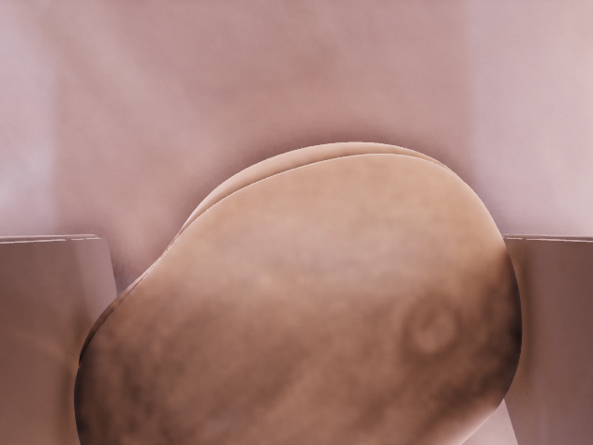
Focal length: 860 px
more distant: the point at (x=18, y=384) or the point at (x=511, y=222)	the point at (x=511, y=222)
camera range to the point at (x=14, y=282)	8.0 cm
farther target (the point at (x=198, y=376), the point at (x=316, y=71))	the point at (x=316, y=71)
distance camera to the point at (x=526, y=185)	12.7 cm
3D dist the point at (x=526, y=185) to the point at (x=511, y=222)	0.6 cm
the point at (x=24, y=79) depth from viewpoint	11.9 cm
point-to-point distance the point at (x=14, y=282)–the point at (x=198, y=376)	2.1 cm
